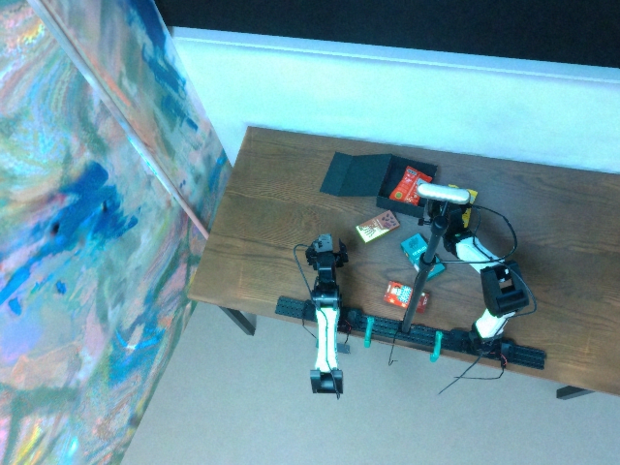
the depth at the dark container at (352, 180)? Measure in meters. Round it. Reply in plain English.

The dark container at (352, 180) appears at a camera distance of 1.8 meters.

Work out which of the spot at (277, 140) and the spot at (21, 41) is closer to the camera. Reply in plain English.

Weighing the spot at (277, 140) against the spot at (21, 41) for camera distance, the nearer is the spot at (21, 41).

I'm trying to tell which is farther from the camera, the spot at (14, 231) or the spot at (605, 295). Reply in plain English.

Comparing the spot at (605, 295) and the spot at (14, 231), the more distant object is the spot at (605, 295).

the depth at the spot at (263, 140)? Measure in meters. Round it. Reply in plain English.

The spot at (263, 140) lies at roughly 2.0 meters from the camera.

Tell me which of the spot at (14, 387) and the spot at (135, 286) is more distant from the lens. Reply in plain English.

Between the spot at (14, 387) and the spot at (135, 286), the more distant from the lens is the spot at (135, 286).

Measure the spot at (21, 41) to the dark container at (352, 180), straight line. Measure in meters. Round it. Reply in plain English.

The 3D distance between the spot at (21, 41) and the dark container at (352, 180) comes to 1.2 meters.

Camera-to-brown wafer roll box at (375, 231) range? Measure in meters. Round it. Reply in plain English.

The brown wafer roll box at (375, 231) sits 1.7 meters from the camera.

